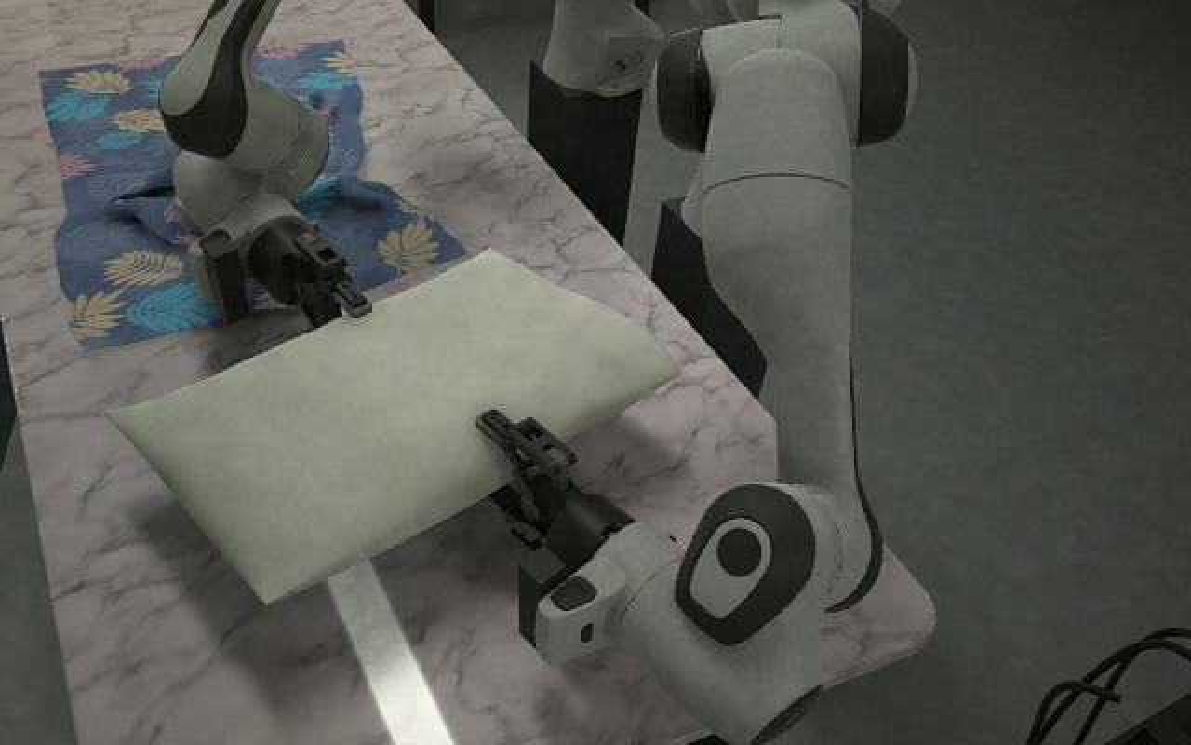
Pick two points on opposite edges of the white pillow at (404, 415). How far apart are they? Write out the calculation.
True size ≈ 42.1 cm
Edge pixels: (186, 508), (630, 320)
Apparent size = sqrt((630 - 186)^2 + (508 - 320)^2) = 482 px
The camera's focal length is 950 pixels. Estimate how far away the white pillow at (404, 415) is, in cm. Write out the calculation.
Distance from the camera = focal length * true size / apparent size = 950 * 42.1 / 482 = 83.0 cm
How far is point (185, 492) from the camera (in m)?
0.768
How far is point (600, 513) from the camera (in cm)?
74.3
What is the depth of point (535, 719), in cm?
75.6
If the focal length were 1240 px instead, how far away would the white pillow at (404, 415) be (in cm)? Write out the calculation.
Distance from the camera = focal length * true size / apparent size = 1240 * 42.1 / 482 = 108.3 cm
